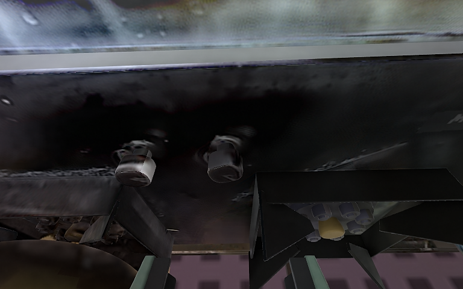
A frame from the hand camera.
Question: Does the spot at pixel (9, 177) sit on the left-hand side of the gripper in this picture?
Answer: Yes.

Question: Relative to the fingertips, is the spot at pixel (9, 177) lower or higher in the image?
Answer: Higher.

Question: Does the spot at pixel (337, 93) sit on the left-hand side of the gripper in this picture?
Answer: No.

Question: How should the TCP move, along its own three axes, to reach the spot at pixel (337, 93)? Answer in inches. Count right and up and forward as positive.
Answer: [3.6, 2.3, 4.2]

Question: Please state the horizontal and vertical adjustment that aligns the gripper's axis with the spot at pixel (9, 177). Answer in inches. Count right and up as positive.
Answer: [-11.2, -2.3]

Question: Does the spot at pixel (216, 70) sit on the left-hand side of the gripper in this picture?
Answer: Yes.

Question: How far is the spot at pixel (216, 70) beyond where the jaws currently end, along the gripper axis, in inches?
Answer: 4.0

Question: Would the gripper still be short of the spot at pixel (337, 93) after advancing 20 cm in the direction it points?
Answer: No.

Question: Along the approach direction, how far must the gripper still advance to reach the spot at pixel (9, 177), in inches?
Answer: 5.5

